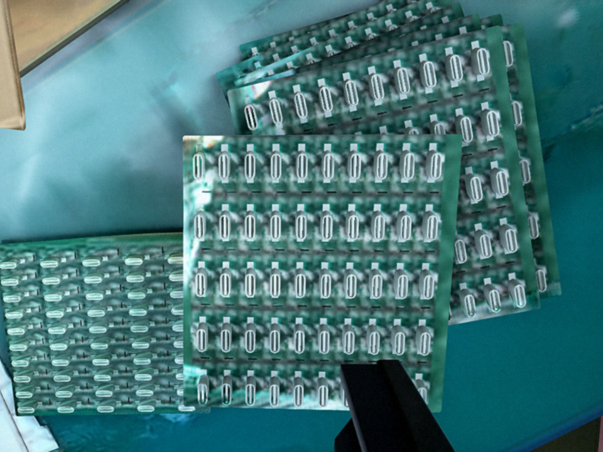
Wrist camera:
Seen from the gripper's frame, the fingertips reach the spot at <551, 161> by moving 14.9 centimetres right, 0.8 centimetres up and 14.0 centimetres forward.
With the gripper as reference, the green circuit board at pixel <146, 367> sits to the left.
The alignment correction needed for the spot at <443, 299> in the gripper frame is 8.3 centimetres right and 1.1 centimetres down.
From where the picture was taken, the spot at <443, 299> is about 22.1 centimetres away.
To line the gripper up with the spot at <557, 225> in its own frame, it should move 15.4 centimetres right and 1.8 centimetres down.
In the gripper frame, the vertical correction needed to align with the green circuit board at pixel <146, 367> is 8.6 centimetres down.
